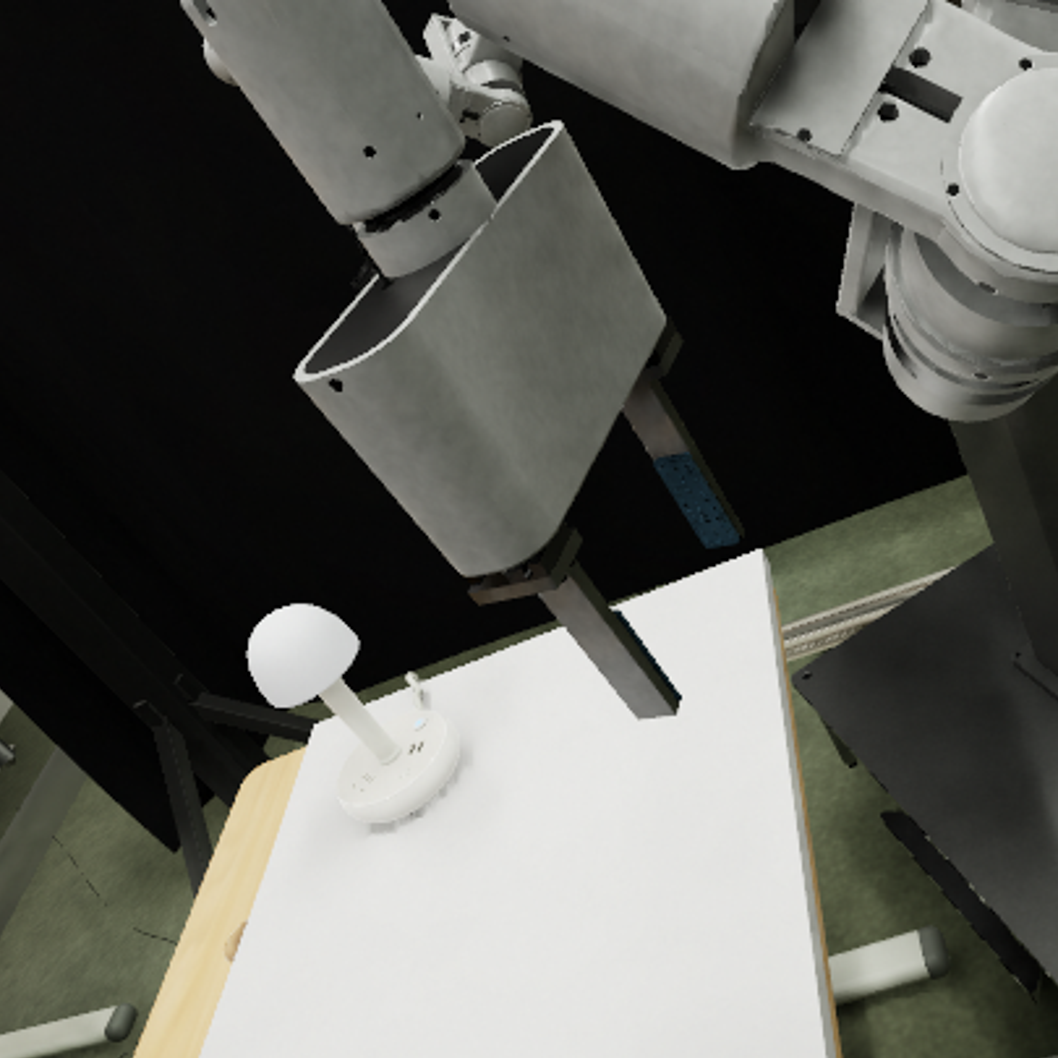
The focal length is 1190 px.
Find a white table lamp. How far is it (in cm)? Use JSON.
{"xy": [293, 651], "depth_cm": 95.2}
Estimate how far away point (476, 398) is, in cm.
38.0
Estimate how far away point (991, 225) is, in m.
0.32
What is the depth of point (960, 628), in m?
1.39
